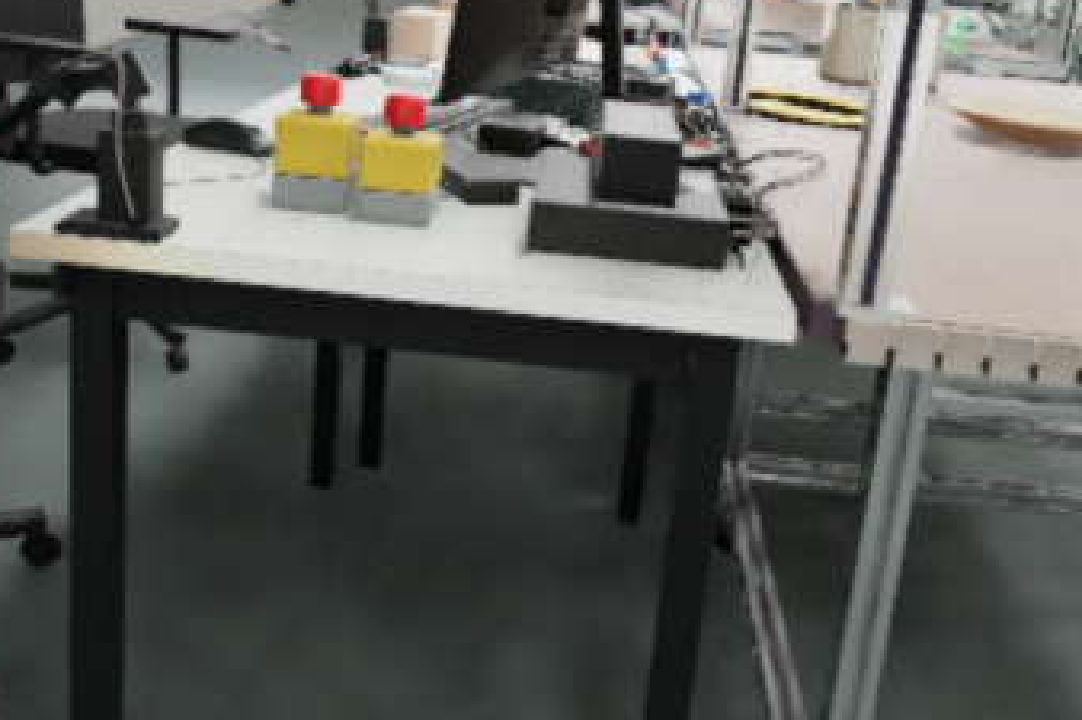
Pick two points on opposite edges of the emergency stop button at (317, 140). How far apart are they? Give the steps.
True size ~ 13.6 cm
Endpoints: (313, 213), (321, 73)
Size in the image = sqrt((321 - 313)**2 + (213 - 73)**2) = 140 px
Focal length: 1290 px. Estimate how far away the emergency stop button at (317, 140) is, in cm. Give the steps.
Depth = focal length * true size / size in the image = 1290 * 13.6 / 140 = 125.3 cm
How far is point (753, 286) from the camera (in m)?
1.18
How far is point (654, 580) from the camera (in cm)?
213.5
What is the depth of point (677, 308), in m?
1.10
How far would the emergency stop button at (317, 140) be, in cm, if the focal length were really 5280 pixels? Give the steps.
Depth = focal length * true size / size in the image = 5280 * 13.6 / 140 = 512.9 cm
